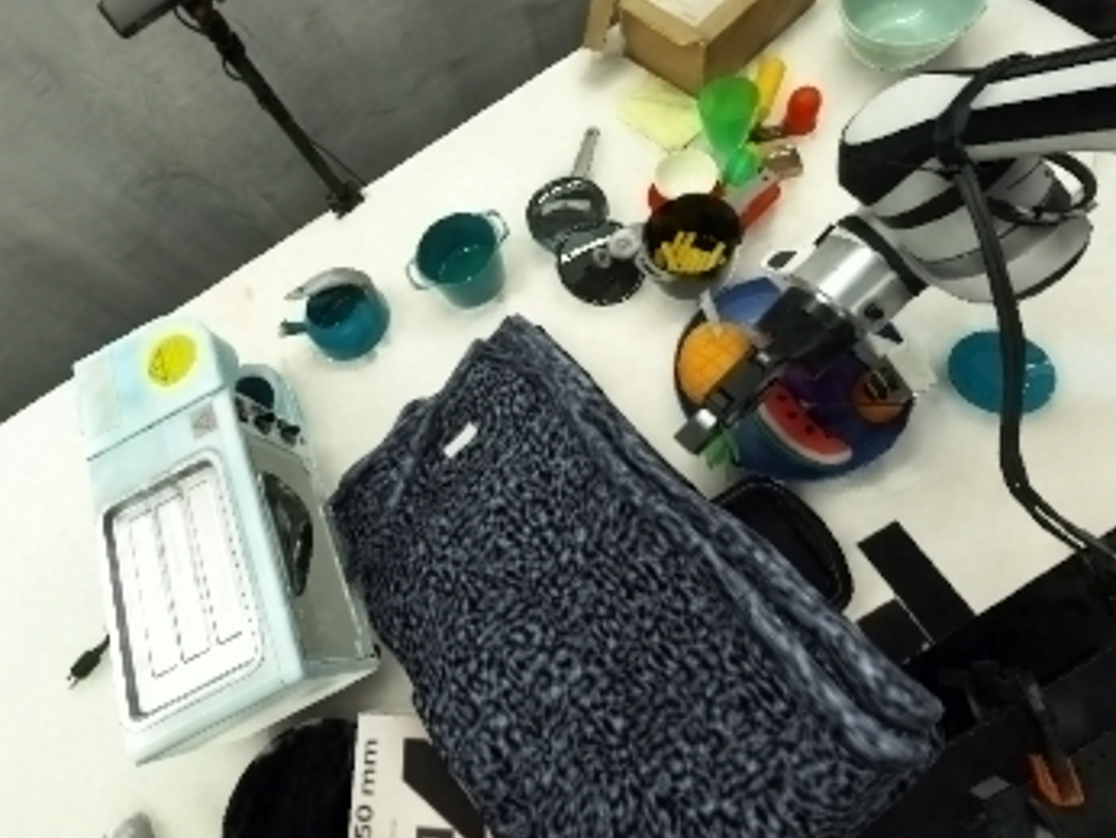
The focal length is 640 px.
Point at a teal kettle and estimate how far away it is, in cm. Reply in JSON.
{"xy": [327, 320], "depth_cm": 95.2}
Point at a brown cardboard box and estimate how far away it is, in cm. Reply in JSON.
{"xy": [682, 1], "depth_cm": 86.5}
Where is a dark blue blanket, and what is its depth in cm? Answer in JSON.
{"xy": [604, 623], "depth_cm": 56.4}
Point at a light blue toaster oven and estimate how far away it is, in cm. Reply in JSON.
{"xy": [237, 417], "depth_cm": 69.4}
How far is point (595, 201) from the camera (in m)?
0.877
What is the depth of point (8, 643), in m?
0.884
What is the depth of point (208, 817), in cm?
73.2
